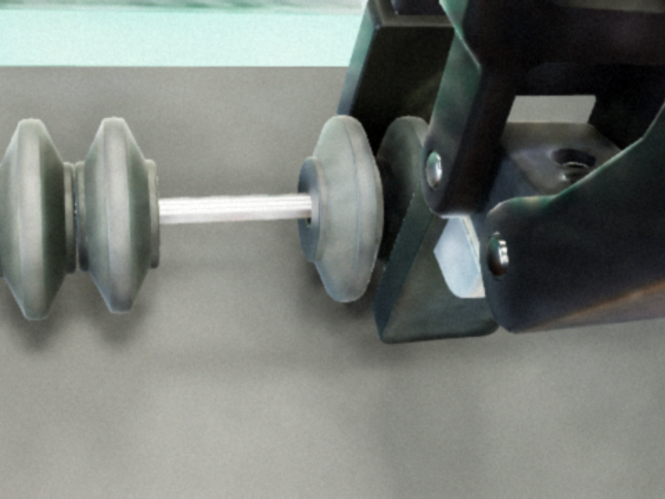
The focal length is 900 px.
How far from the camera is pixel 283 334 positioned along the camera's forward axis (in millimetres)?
159

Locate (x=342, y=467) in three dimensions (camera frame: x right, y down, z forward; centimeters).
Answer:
(0.2, 3.6, 14.6)

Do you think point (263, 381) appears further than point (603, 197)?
Yes

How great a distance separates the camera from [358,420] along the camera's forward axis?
15.2 cm

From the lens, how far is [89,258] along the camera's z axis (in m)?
0.137

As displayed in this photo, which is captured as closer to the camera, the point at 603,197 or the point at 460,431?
the point at 603,197

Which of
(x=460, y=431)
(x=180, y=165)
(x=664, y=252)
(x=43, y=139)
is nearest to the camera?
(x=664, y=252)

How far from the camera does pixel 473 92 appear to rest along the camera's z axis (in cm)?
10.1

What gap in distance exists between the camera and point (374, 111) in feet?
0.515

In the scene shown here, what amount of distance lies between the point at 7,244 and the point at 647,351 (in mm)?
117

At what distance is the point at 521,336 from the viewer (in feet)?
0.552

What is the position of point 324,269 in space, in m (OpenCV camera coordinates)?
(-0.001, 0.003, 0.150)

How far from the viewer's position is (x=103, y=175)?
0.428 ft

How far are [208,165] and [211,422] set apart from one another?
56 millimetres

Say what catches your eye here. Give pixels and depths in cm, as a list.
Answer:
- score bead (36,248): 12.7 cm

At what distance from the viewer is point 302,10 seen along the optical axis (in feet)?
0.916

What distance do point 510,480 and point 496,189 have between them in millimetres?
63

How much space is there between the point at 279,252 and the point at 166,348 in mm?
29
